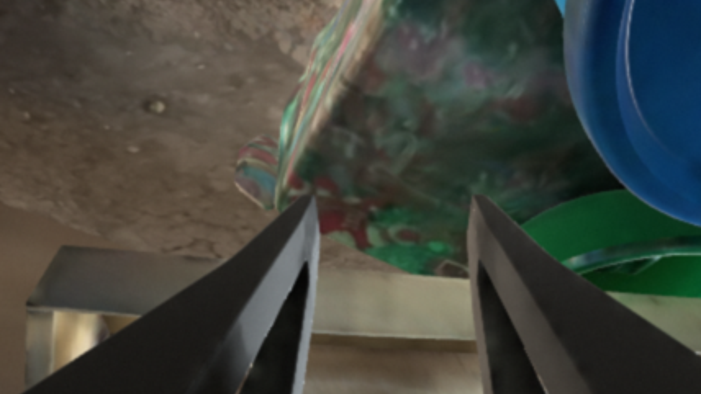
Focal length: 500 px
depth of the surface at (700, 326)
I need it in cm.
around 34.8 centimetres
In this picture, how far from the camera is the surface at (79, 298) in cm?
around 35.0 centimetres
I need to know which is nearer the camera, the surface at (164, 342) or the surface at (66, 342).
the surface at (164, 342)
Nearer to camera: the surface at (176, 283), or the surface at (680, 120)?
the surface at (680, 120)
What's the distance to the surface at (97, 298) from the camera position in cm?
around 35.1 centimetres
Determine the distance from the surface at (97, 298) to the surface at (66, 342). I need it in cm.
around 5.0 centimetres
Any idea how far the surface at (680, 120) is from the surface at (164, 342) in cm?
around 16.4 centimetres
